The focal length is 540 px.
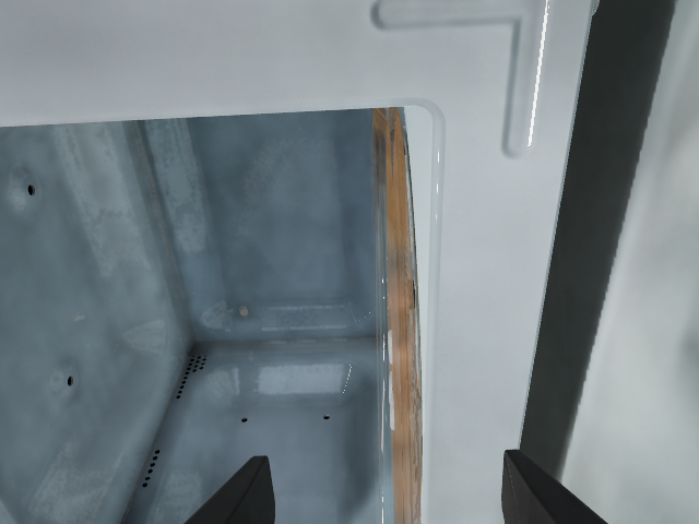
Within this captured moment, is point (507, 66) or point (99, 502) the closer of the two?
point (507, 66)

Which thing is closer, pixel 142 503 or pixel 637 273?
pixel 637 273

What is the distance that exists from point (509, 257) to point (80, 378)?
311mm

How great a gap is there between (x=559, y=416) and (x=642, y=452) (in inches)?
2.33

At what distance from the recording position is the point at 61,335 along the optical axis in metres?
0.326

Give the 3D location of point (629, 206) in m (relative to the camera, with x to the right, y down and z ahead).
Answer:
(0.070, -0.014, 0.134)

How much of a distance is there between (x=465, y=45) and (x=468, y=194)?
0.104ft

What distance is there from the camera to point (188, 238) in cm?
43.0

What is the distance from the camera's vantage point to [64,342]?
329mm

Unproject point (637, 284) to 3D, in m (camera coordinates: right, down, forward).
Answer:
(0.071, 0.005, 0.132)

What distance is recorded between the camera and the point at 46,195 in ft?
1.036

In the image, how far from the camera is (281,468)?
395 mm

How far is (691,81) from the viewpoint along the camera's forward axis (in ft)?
0.351

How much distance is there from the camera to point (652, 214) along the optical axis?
124mm

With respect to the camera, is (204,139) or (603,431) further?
(204,139)

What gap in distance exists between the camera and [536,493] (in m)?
0.081

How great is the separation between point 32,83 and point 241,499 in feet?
0.295
